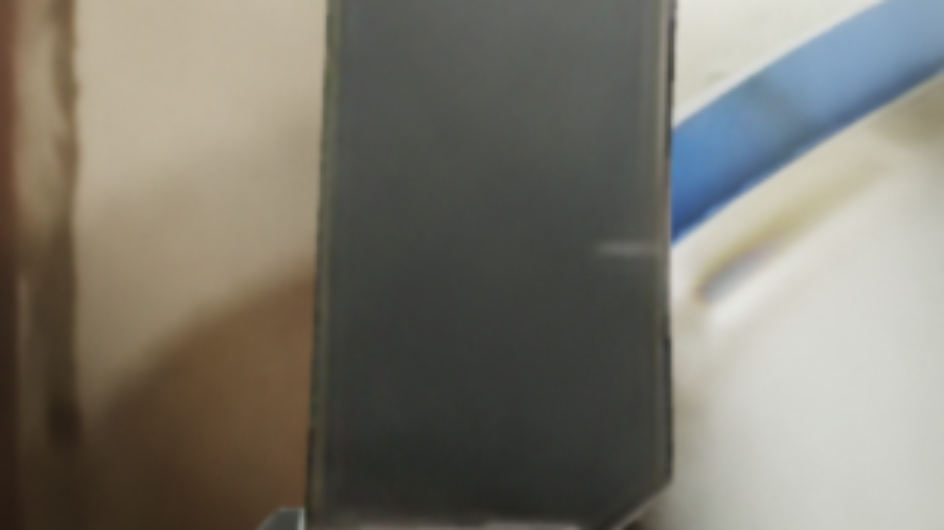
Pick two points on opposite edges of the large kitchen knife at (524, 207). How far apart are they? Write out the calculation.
True size ~ 3.1 cm
Edge pixels: (320, 202), (670, 211)
Size in the image = sqrt((670 - 320)**2 + (211 - 202)**2) = 350 px
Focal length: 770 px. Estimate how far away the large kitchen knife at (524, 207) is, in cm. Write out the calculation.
Distance = focal length * true size / size in the image = 770 * 3.1 / 350 = 6.8 cm
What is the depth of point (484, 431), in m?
0.067
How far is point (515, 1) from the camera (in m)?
0.067
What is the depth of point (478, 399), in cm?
6.7
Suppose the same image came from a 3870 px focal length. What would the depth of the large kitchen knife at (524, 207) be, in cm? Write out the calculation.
Distance = focal length * true size / size in the image = 3870 * 3.1 / 350 = 34.3 cm
